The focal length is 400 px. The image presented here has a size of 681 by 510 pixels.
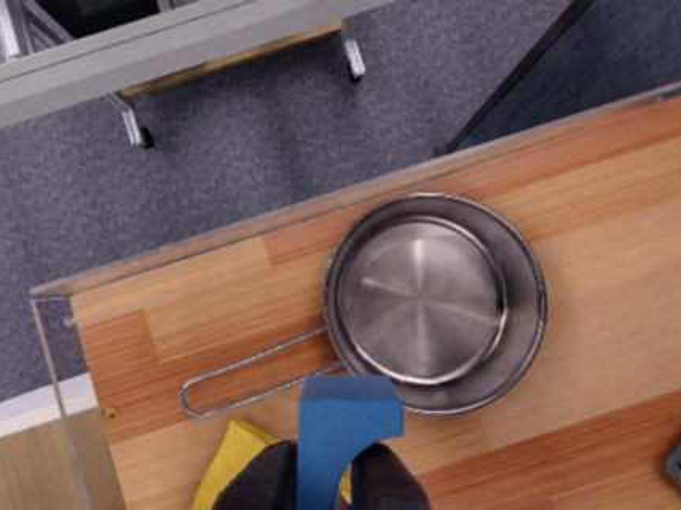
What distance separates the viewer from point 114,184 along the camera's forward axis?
807mm

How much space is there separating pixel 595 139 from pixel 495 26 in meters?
0.781

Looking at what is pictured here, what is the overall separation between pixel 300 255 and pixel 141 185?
28.71 inches

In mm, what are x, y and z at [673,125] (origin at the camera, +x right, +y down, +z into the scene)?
(175, -68, 216)

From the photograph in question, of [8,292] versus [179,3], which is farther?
[8,292]

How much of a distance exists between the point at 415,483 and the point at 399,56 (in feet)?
2.885

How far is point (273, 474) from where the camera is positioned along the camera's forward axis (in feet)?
0.356

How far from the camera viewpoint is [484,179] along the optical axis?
0.212 m

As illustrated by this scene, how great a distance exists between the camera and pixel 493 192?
212mm

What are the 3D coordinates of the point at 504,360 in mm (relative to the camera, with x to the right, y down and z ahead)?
(77, 50, 191)

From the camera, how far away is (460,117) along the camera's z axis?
32.80 inches

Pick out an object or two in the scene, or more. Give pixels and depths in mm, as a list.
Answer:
- blue arch block (348, 424): 112 mm
- brown rectangular panel (3, 421): 311 mm
- silver metal pan (429, 324): 205 mm

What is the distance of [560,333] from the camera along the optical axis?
208mm

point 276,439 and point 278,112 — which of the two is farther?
point 278,112

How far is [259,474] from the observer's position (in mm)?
108

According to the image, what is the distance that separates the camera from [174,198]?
808 mm

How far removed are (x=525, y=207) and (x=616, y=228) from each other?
0.157ft

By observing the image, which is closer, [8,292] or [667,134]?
[667,134]
